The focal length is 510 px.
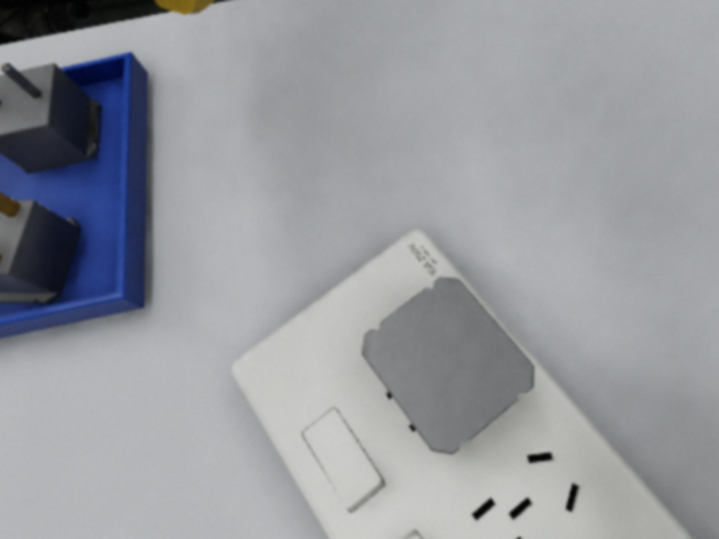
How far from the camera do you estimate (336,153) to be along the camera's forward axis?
23.6cm

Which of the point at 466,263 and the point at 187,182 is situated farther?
the point at 187,182

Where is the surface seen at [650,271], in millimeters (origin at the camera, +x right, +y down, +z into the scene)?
(115, 1, 195)

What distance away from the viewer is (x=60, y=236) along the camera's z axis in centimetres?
22.7

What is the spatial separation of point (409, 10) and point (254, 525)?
0.25 meters

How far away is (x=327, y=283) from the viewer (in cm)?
21.6

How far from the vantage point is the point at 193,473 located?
0.654ft

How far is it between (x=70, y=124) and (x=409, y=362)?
0.20 metres

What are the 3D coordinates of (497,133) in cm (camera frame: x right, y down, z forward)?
(6.4, -6.2, 22.6)

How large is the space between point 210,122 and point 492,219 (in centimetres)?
14.7

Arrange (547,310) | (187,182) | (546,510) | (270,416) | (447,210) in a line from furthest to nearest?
(187,182) > (447,210) > (547,310) > (270,416) > (546,510)

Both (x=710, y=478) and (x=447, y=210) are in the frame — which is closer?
(x=710, y=478)

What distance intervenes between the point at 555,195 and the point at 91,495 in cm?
21.8

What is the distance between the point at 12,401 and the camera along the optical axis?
22.1 centimetres

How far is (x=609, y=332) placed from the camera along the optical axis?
0.625 feet

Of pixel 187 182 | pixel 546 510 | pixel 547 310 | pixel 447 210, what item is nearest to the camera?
pixel 546 510

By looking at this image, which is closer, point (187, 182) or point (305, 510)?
point (305, 510)

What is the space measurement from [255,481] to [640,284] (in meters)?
0.16

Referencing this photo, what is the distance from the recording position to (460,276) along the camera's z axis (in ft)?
0.59

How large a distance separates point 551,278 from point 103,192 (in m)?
0.21

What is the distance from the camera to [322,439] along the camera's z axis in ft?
0.56

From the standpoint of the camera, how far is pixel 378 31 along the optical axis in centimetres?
25.7

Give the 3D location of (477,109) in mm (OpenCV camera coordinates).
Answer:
(56, -76, 232)
